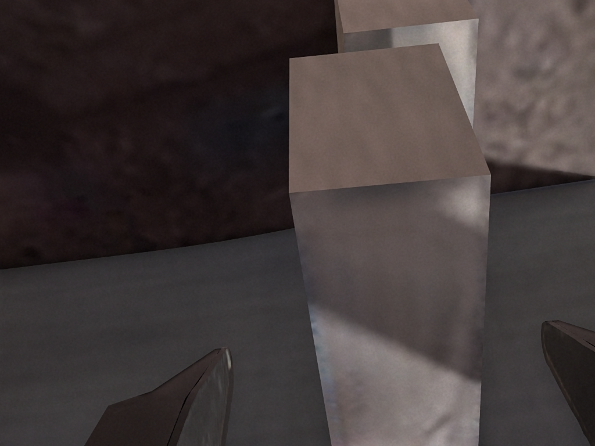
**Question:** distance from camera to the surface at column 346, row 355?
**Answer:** 0.108 meters.

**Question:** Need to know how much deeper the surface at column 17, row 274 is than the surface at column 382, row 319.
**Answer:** 0.108 meters.

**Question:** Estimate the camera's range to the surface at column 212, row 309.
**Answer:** 0.189 meters.

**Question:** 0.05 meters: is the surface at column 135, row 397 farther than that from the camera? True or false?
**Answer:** True.

